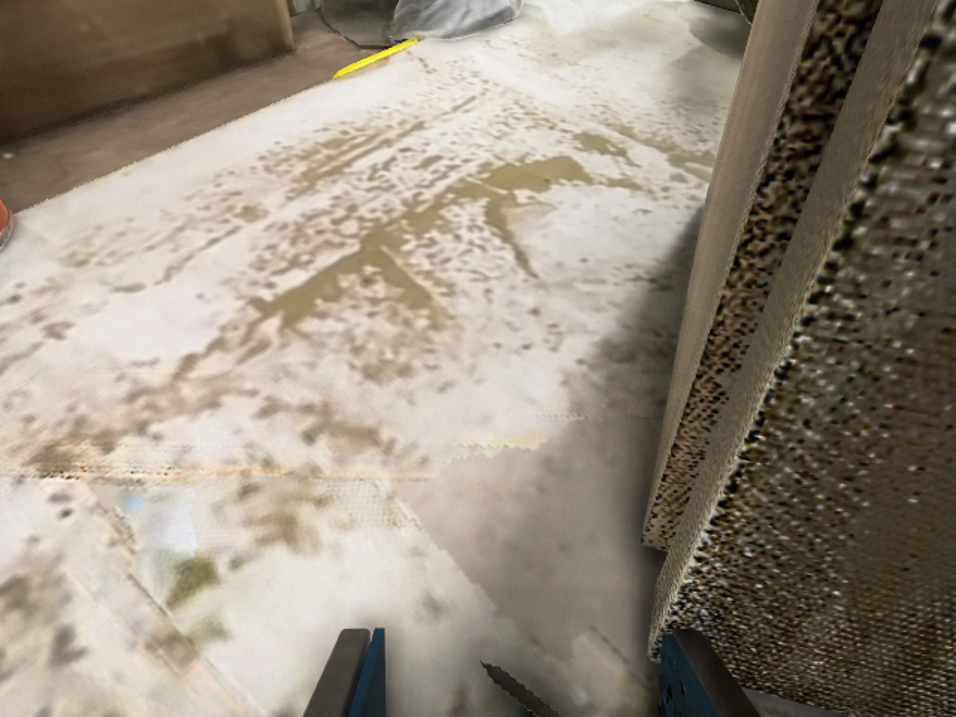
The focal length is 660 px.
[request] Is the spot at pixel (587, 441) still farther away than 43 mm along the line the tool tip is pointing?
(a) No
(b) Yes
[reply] (b)
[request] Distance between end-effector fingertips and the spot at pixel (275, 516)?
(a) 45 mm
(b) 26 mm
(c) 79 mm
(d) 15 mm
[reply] (c)
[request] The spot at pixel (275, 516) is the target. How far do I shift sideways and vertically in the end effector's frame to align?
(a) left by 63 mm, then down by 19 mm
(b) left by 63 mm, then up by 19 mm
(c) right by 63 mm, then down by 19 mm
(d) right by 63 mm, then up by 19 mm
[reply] (b)
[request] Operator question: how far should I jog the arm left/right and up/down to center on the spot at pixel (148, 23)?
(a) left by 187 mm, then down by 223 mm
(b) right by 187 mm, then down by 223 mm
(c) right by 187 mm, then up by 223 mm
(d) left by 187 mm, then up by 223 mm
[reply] (d)
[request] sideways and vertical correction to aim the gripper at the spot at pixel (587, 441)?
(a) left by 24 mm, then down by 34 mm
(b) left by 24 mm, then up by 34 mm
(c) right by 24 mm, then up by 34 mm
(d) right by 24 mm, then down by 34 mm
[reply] (c)
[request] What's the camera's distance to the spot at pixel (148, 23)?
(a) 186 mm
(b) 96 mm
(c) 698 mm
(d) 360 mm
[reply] (d)
